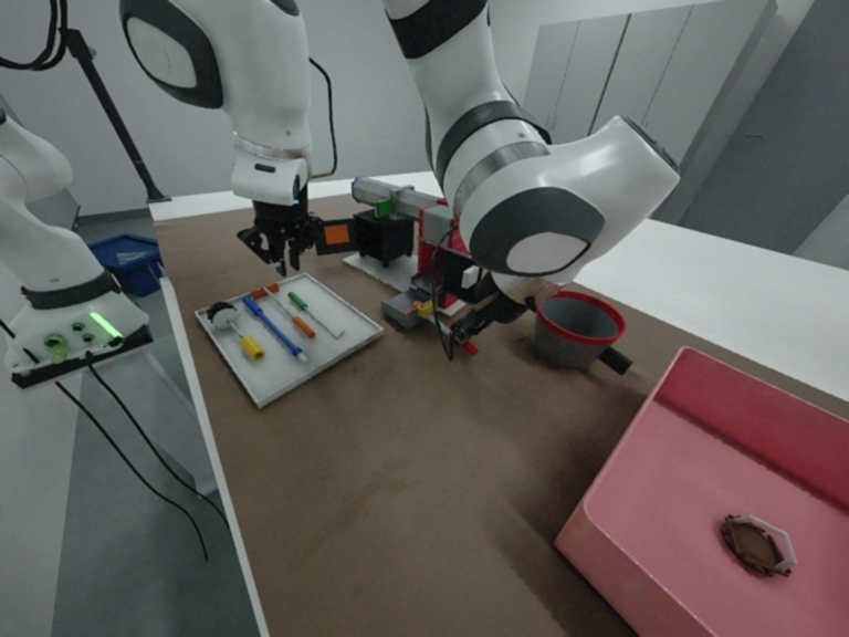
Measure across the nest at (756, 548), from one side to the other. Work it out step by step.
True size ≈ 4.8 cm
Opposite edges: (748, 566), (768, 524)
Size in the image = √((768 - 748)² + (566 - 524)²) = 47 px
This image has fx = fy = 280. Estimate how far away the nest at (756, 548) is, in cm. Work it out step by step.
Depth = focal length · true size / size in the image = 280 · 4.8 / 47 = 28.6 cm
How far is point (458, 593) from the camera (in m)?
0.26
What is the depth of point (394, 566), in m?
0.27
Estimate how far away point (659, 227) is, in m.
1.11
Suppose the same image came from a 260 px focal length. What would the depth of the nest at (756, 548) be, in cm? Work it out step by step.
Depth = focal length · true size / size in the image = 260 · 4.8 / 47 = 26.6 cm
